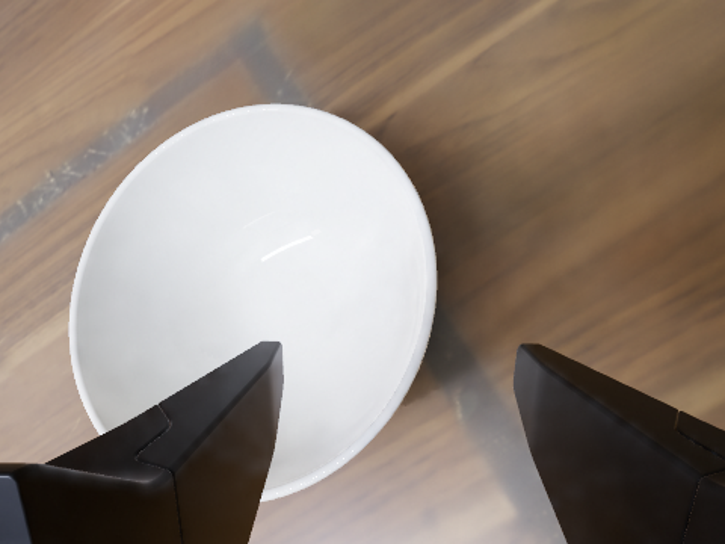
Input: Which one is less deep in the scene, the surface at (586, 165) or the surface at (604, 503)?
(A) the surface at (586, 165)
(B) the surface at (604, 503)
Output: (B)
Input: Any idea how far the surface at (384, 522) is from the surface at (21, 284)?
(A) 47.6cm
(B) 23.5cm
Output: (B)
Input: What's the z-distance of the surface at (419, 50) from the camera?
(A) 26.6cm
(B) 12.2cm
Output: (A)
Input: Let me check the distance from the surface at (419, 50) to the surface at (493, 79).
(A) 6.2cm
(B) 2.6cm
(C) 9.6cm
(D) 4.1cm
Output: (D)
Input: Please verify whether the lens is less than 44cm from the surface at (493, 79).
(A) No
(B) Yes
Output: (B)
Input: In the actual world, the surface at (586, 165) is how far from the surface at (604, 503)?
(A) 18.0cm
(B) 35.9cm
(C) 25.4cm
Output: (A)
Input: Taking 70cm as the threshold, is the surface at (21, 284) beyond it from the camera?
(A) No
(B) Yes
Output: (A)
Input: Tell me the distance from the camera to the surface at (384, 522).
(A) 8.6cm
(B) 13.6cm
(C) 5.4cm
(D) 21.6cm
Output: (D)
